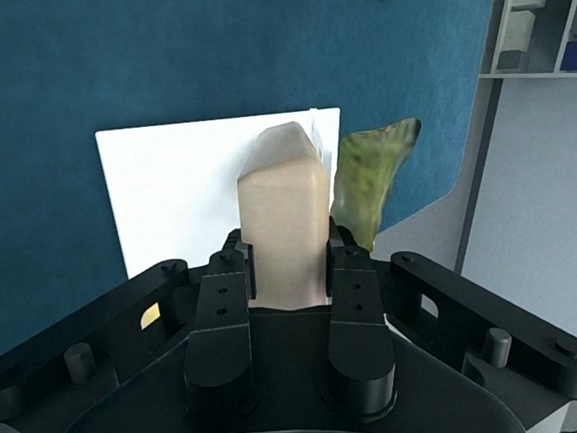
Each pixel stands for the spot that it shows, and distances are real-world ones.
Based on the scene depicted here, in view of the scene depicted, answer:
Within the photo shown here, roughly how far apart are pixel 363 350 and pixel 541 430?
0.040 m

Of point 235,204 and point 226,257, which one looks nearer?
point 226,257

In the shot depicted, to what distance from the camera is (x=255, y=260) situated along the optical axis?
130mm

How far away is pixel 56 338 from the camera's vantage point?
8.0 centimetres

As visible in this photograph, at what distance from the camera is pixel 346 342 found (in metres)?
0.064

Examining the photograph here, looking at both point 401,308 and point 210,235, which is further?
point 210,235

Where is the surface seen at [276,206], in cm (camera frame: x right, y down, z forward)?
(-0.4, -0.4, 11.9)

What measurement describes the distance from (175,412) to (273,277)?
7.2 cm

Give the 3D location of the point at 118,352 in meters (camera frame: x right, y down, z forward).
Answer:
(-0.045, 0.036, 0.089)

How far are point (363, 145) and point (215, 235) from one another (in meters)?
0.152

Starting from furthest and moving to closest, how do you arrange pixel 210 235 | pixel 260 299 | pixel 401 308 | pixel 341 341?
pixel 210 235 > pixel 260 299 > pixel 401 308 > pixel 341 341

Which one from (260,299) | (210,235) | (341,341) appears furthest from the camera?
(210,235)

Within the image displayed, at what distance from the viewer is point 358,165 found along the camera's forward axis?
0.439 feet

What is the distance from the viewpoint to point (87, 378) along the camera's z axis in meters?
0.077

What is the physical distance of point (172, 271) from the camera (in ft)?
0.355

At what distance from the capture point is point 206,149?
223mm

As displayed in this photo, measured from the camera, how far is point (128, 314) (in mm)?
91

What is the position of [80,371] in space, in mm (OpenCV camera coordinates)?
(-46, 35, 75)

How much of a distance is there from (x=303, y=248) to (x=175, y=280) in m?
0.045

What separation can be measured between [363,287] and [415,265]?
0.030 meters

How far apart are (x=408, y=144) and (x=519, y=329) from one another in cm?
5.6

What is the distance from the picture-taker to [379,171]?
118 millimetres
